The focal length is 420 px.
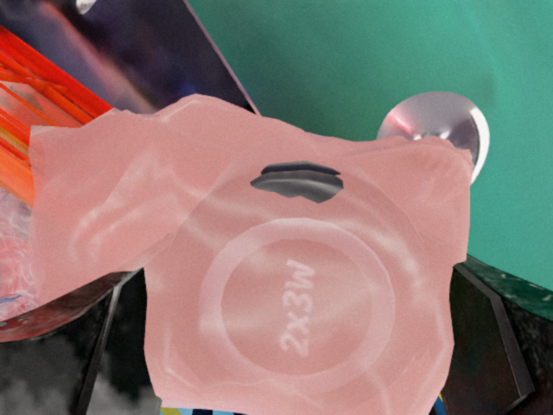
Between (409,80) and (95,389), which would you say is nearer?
(95,389)

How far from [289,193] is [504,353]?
5.9 cm

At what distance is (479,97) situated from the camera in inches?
13.39

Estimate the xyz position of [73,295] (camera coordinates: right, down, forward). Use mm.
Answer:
(-47, 20, 97)

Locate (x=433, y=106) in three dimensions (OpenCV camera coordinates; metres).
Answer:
(0.127, -0.082, 0.343)

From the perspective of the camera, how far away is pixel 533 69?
33.3cm

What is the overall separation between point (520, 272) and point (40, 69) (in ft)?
2.14

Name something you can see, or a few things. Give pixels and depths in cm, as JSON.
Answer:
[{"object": "translucent pink packet", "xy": [369, 258], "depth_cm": 10.5}]

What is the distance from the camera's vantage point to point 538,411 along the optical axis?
80 mm

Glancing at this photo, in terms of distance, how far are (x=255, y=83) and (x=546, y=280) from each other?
1.001 feet

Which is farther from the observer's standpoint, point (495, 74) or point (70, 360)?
point (495, 74)

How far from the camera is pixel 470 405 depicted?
0.10m

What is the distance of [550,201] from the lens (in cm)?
35.6

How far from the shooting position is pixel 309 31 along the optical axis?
33.6cm

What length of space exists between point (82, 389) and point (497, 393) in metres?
0.09

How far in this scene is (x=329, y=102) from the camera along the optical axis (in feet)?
1.14

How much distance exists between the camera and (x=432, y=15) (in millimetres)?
328

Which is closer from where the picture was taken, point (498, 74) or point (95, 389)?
point (95, 389)
